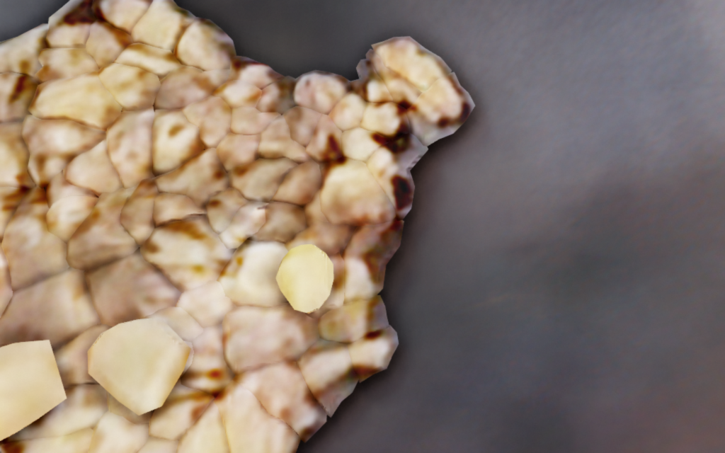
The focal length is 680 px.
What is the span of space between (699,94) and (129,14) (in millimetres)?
298

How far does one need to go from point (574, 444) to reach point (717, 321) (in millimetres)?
62

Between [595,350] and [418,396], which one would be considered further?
[418,396]

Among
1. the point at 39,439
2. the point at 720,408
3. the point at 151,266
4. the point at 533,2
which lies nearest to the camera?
the point at 720,408

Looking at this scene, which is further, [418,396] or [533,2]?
[533,2]

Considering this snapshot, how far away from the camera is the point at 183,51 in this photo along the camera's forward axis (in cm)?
38.4

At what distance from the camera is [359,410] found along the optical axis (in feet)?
0.914

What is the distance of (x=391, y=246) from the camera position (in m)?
0.319

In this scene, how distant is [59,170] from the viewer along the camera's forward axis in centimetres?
34.7

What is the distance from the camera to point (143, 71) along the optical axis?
0.374 m

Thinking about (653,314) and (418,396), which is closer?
(653,314)

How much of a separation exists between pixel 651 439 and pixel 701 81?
152mm

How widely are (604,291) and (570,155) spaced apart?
7.4 centimetres

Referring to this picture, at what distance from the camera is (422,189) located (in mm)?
347

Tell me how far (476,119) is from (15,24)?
0.876 feet

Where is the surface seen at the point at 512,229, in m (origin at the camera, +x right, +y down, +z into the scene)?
(0.068, 0.001, 0.307)

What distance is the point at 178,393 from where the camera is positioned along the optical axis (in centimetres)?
28.7

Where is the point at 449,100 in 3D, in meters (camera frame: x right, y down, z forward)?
(0.044, -0.063, 0.336)

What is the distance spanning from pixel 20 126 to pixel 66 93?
3.0 cm

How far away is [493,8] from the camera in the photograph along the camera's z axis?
357mm

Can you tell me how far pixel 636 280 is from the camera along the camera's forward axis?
255 mm

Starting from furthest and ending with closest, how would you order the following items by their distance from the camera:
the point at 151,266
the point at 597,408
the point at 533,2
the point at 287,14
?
the point at 287,14 > the point at 533,2 > the point at 151,266 > the point at 597,408

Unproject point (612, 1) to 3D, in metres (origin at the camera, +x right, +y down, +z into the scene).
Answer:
(0.118, -0.106, 0.318)
